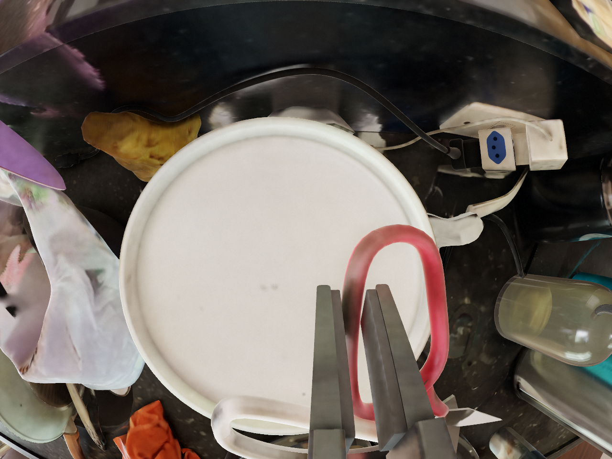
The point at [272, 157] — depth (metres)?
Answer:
0.162
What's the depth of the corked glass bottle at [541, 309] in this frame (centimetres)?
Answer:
25.0
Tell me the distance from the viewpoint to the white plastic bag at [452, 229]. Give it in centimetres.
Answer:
22.9
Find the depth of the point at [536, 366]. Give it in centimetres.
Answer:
29.6
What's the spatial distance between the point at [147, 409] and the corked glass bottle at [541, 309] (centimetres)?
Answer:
49.6
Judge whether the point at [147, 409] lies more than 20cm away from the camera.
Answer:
Yes
